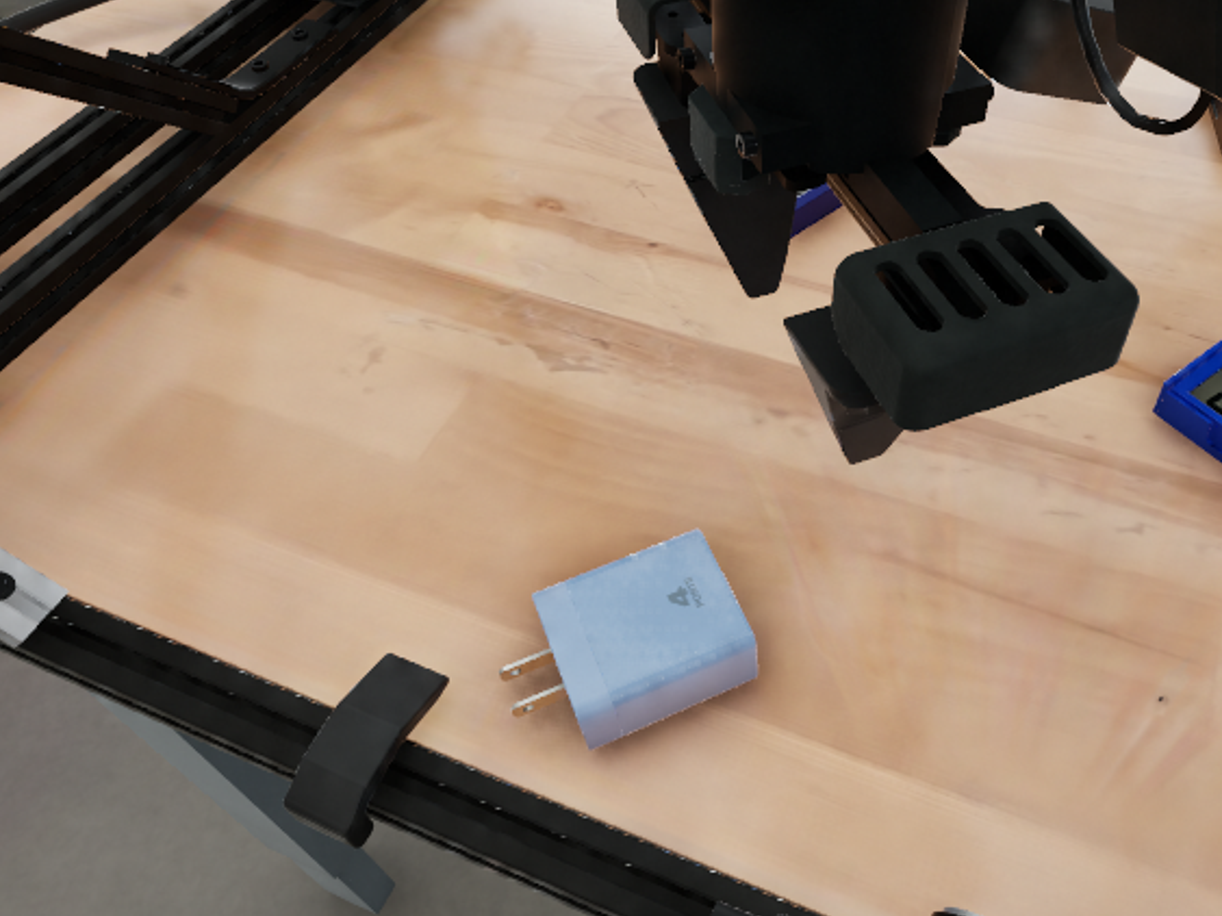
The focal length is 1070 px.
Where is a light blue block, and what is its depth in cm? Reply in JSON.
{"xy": [637, 632], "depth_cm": 31.1}
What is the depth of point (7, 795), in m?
1.163
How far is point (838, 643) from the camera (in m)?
0.338
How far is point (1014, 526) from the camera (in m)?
0.365
